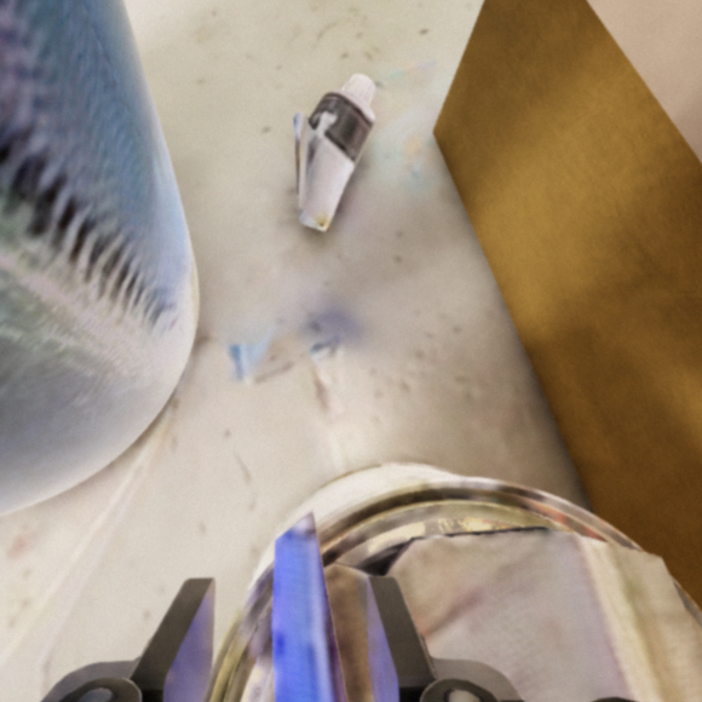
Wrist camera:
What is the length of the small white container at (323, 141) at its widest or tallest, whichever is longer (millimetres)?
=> Roughly 66 millimetres.
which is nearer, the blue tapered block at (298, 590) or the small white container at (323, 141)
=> The blue tapered block is nearer the lens.
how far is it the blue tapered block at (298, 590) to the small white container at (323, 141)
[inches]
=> ~8.1 inches
